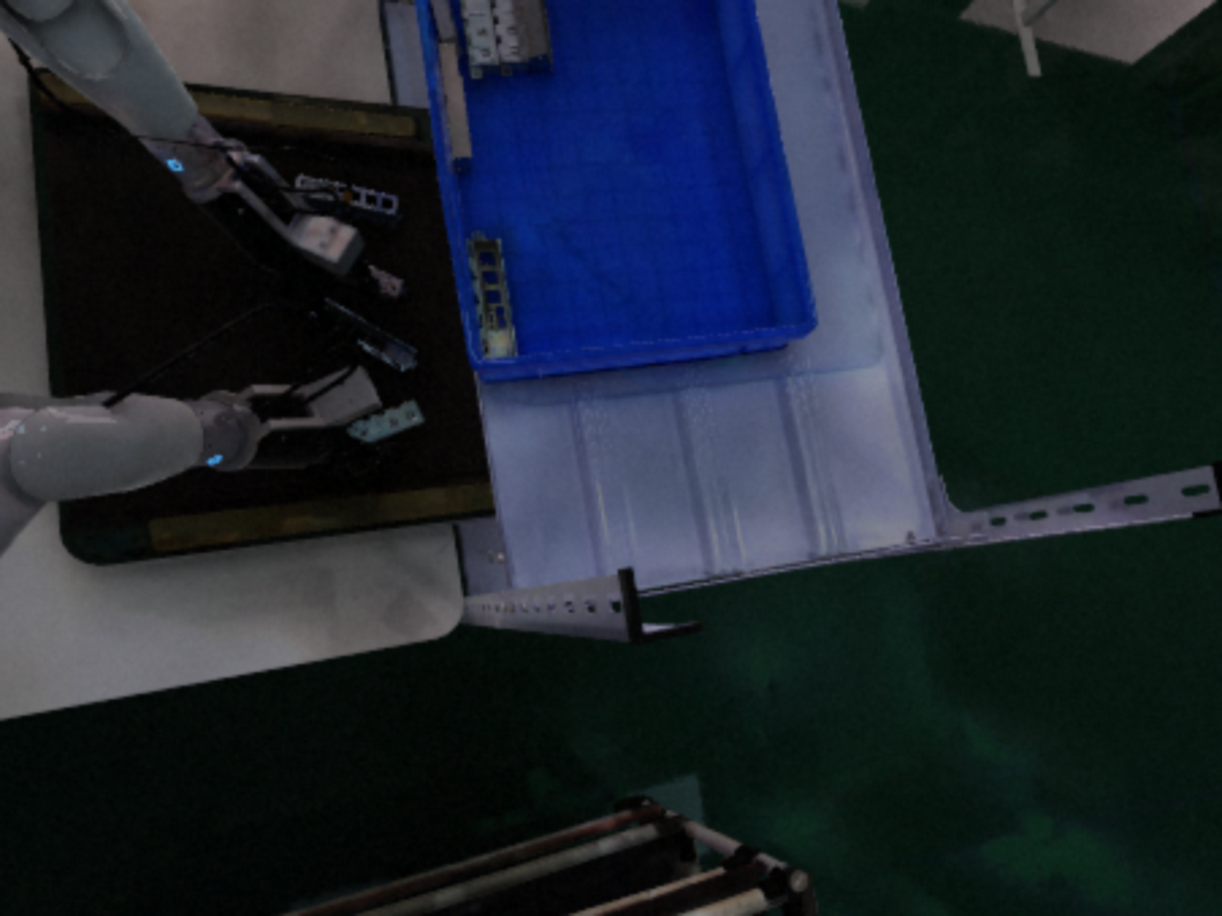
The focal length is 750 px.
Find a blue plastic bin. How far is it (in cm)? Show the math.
Location: (611, 196)
Edge pixels: (441, 197), (785, 150)
Size in the image = √((785 − 441)² + (197 − 150)²) = 347 px
Real size ≈ 35.4 cm
Depth = focal length × real size / size in the image = 750 × 35.4 / 347 = 76.5 cm
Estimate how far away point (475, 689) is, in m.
1.633
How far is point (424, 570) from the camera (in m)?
1.009
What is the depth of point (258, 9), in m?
1.037
